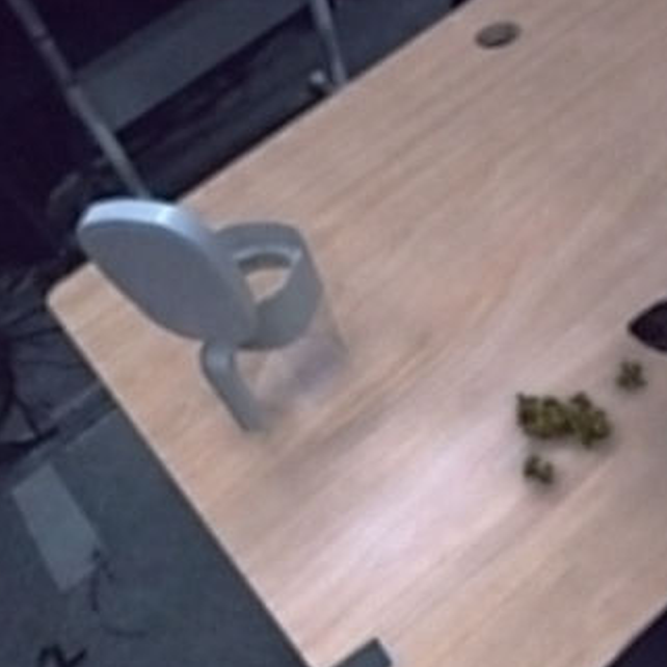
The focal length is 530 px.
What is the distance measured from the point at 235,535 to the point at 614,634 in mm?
248

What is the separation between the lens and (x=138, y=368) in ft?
1.639

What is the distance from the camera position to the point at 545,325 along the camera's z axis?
0.400 m

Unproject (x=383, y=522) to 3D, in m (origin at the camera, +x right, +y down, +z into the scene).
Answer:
(0.033, 0.129, 0.324)

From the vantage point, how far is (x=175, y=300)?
319 mm

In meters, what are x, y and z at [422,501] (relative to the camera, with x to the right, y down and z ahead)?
(0.059, 0.116, 0.326)

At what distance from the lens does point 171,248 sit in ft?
0.936

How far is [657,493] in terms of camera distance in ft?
0.930

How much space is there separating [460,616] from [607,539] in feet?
0.323

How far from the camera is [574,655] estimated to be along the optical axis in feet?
0.761

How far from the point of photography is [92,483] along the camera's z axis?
127.6 cm

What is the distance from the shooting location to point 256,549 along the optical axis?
1.109ft
